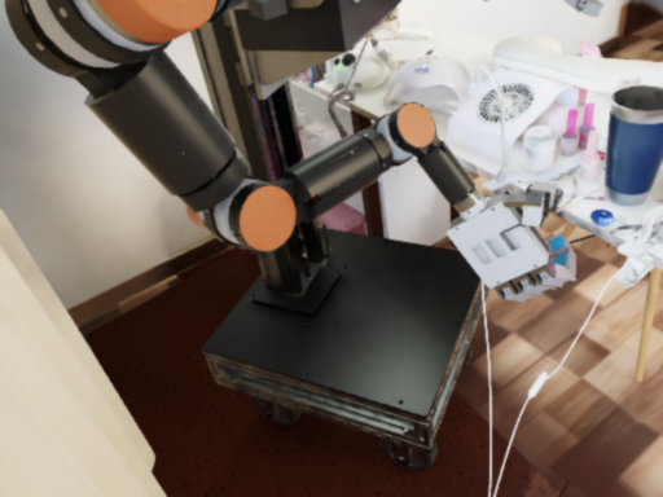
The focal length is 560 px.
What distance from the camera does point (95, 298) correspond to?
2044 millimetres

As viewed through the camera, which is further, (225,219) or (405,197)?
(405,197)

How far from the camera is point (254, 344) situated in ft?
4.324

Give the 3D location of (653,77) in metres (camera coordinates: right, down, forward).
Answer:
(0.574, -0.306, 0.995)

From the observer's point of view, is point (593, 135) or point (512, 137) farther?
point (512, 137)

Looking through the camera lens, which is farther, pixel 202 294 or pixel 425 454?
pixel 202 294

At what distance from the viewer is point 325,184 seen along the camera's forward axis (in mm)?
720

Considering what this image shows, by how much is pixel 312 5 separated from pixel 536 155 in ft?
1.588

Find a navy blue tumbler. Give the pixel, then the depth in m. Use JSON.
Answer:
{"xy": [639, 127], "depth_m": 0.798}

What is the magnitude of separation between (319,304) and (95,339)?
101.2cm

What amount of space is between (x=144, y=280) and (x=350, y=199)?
2.865 feet

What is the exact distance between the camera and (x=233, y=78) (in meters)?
1.029

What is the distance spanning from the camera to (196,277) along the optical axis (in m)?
2.154

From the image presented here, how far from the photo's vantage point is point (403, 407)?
3.682 ft

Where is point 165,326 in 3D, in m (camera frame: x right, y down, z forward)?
(-0.585, 0.275, 1.961)

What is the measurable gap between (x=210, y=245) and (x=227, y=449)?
919mm

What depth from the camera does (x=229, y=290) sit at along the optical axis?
6.770ft

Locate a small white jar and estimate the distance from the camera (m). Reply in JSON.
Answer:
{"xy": [541, 155], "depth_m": 0.982}

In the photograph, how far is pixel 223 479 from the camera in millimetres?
1464

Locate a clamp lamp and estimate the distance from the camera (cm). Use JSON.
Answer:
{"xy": [639, 249], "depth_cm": 78.0}
